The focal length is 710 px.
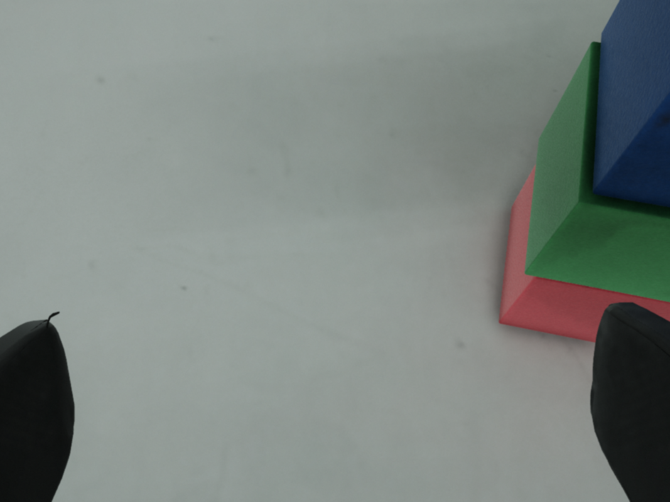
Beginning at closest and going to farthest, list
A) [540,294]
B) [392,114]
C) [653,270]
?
[653,270] < [540,294] < [392,114]

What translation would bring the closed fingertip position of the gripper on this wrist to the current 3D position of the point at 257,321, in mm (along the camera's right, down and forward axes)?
(-28, 8, 145)

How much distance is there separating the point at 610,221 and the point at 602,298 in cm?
5.3

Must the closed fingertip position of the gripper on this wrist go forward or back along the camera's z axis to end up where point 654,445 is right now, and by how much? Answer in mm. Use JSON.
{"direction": "back", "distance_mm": 18}

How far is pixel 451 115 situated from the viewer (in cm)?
30.0

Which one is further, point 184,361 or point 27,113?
point 27,113

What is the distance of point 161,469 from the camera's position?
9.52 inches

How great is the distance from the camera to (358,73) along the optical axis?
12.09 inches

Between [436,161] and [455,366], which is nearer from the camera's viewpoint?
[455,366]

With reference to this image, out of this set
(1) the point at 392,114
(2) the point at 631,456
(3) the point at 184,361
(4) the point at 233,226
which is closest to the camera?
(2) the point at 631,456

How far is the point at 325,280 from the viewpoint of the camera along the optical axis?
0.27 m

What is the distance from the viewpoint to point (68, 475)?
24.0 centimetres

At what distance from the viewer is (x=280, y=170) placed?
28.8 centimetres

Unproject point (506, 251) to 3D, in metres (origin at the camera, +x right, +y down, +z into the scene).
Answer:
(0.066, 0.000, 0.276)

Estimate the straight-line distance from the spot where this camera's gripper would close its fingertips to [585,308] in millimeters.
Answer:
143

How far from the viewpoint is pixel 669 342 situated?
0.321 feet

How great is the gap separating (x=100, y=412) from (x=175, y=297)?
49 mm

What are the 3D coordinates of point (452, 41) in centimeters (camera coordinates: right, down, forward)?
(5.2, -9.3, 31.5)

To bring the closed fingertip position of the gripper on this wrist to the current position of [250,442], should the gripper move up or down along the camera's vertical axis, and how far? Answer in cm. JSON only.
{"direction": "down", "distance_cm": 4.8}

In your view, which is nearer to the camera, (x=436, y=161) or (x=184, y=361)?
(x=184, y=361)

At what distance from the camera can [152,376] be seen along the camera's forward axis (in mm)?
254

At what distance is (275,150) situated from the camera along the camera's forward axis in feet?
0.96

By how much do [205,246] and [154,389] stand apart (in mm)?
58

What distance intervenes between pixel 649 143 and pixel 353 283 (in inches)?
5.40

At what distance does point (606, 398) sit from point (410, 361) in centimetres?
14.7

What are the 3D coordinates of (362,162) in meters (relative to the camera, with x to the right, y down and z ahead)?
(0.011, -0.036, 0.290)

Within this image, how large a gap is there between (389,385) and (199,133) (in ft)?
0.42
